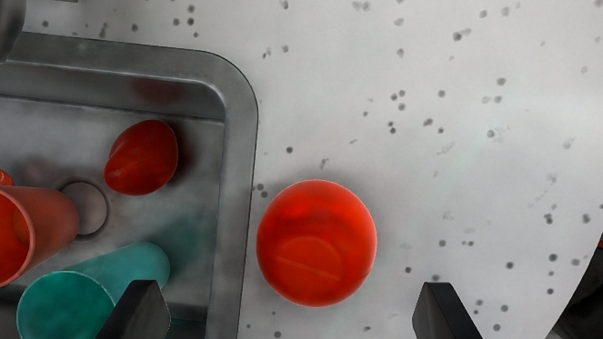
<question>What's the camera's distance to point 159,237? A rough figure will do.</question>
<answer>Looks like 20cm.</answer>
<question>Can you estimate how far point 159,237 is from the red cup near 34,227? A rough figure will do.</question>
<answer>Around 7cm.</answer>
<question>I'm wondering how far point 128,255 is from point 26,124. A rough figure will do.</question>
<answer>12cm</answer>
<question>How far back is point 216,174 relative to point 179,91, as seen by the camera? A rough figure will do.</question>
<answer>By about 6cm.</answer>
<question>Please report the distance between the lens and the red cup near 34,227. A rough figure will do.</question>
<answer>I'd estimate 16cm.</answer>
